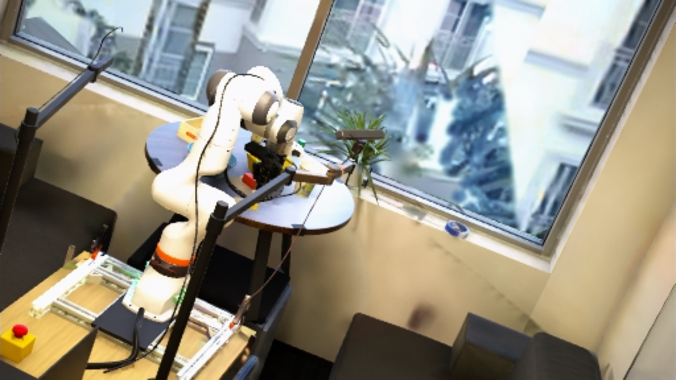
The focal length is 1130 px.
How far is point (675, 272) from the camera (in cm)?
405.3
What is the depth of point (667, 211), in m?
4.459
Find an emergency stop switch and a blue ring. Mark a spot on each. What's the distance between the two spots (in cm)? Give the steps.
Emergency stop switch: at (16, 342), depth: about 289.4 cm
Blue ring: at (450, 224), depth: about 470.5 cm
Offset in the image plane: about 131.6 cm
Depth offset = 470.5 - 289.4 = 181.1 cm
Distance = sqrt(offset in the image plane^2 + depth offset^2) = sqrt(131.6^2 + 181.1^2) = 223.9 cm
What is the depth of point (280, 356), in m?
4.923
